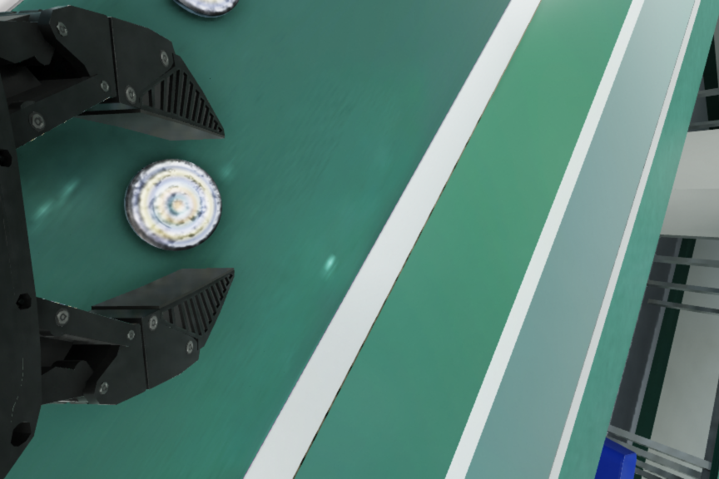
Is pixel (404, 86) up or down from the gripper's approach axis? up
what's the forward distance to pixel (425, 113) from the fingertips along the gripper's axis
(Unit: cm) 15.6 cm
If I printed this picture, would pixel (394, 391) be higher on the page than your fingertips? no
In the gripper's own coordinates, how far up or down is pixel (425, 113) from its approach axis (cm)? up 7.1 cm
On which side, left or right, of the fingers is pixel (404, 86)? right
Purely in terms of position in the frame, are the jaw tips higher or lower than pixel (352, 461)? higher
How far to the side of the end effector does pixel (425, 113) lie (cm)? right 12.3 cm
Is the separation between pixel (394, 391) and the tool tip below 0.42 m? yes
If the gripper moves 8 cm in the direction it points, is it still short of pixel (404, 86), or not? yes
